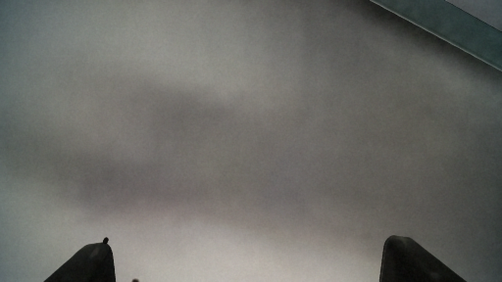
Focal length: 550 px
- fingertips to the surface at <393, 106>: Right 0.049 m, up 0.017 m and forward 0.067 m
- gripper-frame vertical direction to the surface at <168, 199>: Down
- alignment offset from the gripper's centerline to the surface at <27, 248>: Left 0.071 m and down 0.027 m
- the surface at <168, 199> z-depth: 0.182 m
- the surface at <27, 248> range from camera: 0.182 m
